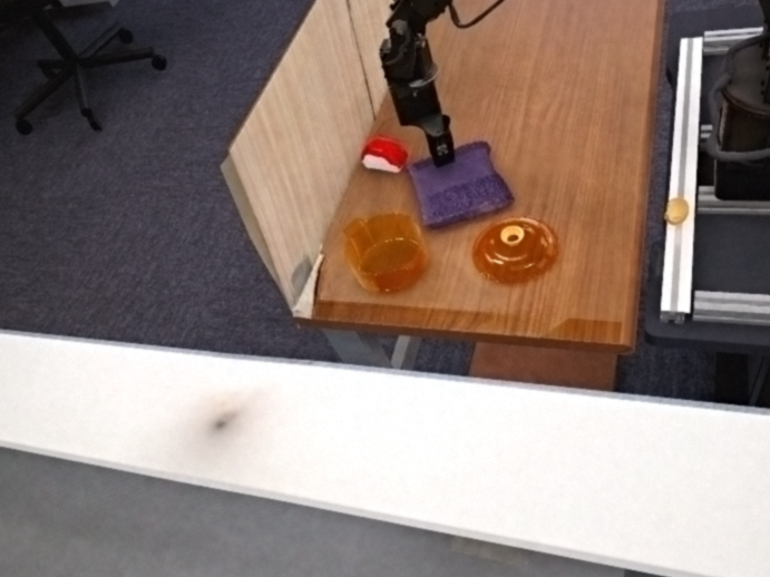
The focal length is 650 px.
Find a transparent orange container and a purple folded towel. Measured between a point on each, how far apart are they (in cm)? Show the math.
Transparent orange container: pixel (387, 264), depth: about 70.1 cm
Purple folded towel: pixel (464, 191), depth: about 71.3 cm
Difference in the image plane: about 11.7 cm
Depth difference = 71.3 - 70.1 = 1.2 cm
Straight-line distance = sqrt(difference in the image plane^2 + depth difference^2) = sqrt(11.7^2 + 1.2^2) = 11.8 cm
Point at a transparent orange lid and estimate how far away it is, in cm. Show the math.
Pixel: (509, 252)
Edge pixels: (472, 250), (559, 250)
Span in pixels = 559 - 472 = 87 px
Actual span: about 8.8 cm
Distance = focal length * actual span / span in pixels = 650 * 8.8 / 87 = 65.7 cm
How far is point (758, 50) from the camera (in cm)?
58.5
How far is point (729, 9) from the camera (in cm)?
82.4
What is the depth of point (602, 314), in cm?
59.7
